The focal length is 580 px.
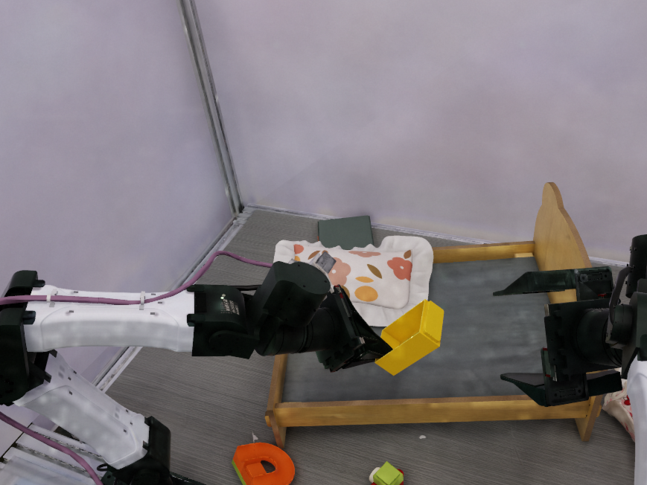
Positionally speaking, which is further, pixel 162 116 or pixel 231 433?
pixel 162 116

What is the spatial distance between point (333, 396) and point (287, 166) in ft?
2.20

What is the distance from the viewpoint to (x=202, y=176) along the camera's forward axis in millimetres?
1428

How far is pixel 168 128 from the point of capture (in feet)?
4.19

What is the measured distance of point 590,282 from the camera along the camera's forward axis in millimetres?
644

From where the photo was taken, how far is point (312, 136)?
1.35 meters

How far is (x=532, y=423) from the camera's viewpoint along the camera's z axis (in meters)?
0.94

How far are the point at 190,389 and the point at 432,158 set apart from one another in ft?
2.27

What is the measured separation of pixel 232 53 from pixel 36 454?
89.5cm

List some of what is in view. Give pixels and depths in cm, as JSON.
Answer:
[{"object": "yellow toy block", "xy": [422, 337], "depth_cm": 74.6}]

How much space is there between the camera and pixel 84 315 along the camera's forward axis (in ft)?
2.08

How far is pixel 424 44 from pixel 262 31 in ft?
1.15

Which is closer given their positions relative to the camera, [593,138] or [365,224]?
[593,138]

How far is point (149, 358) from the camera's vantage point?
3.781ft

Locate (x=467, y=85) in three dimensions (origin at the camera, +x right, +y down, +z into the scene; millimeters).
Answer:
(279, -306, 1127)

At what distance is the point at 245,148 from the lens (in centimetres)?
144.9

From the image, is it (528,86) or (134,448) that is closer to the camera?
(134,448)

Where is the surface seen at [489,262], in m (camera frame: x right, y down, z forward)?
(0.327, 0.040, 1.141)
